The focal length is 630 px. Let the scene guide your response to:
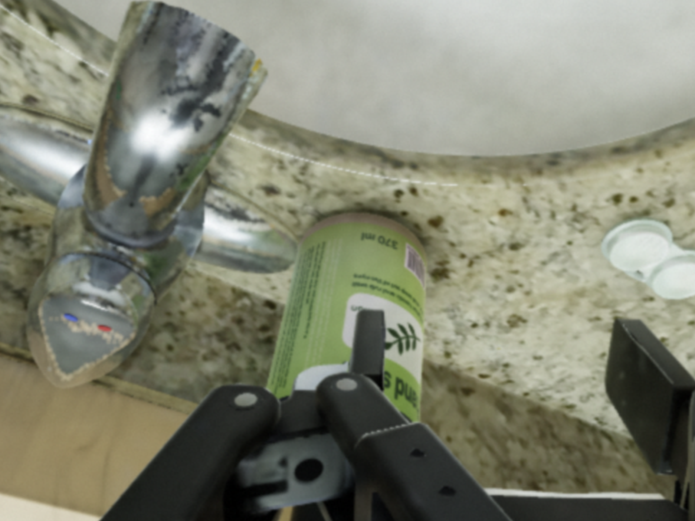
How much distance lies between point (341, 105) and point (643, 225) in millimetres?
160

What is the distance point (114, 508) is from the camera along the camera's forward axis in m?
0.089

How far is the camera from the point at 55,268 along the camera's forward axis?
247mm

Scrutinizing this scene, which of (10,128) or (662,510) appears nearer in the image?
(662,510)

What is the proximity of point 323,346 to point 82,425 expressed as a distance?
0.386 feet

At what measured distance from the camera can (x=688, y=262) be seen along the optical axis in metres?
0.296

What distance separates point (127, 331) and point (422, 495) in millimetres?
110

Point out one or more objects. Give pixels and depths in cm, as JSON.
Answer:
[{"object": "metal tap", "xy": [161, 101], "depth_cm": 17.9}, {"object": "silver tap", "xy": [84, 344], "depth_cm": 18.1}]

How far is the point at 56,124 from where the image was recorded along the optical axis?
28.2cm

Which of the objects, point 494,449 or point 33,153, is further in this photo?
point 494,449

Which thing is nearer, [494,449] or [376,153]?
[376,153]

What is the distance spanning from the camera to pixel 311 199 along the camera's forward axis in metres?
0.305

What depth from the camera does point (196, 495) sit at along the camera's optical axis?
0.092m

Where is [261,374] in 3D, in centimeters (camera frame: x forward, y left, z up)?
(34.1, 4.6, -6.1)

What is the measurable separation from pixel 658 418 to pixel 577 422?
0.328 m

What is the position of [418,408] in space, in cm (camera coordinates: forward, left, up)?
(26.2, -2.9, -6.1)

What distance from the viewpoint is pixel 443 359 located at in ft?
1.310

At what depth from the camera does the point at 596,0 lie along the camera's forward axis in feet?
1.050
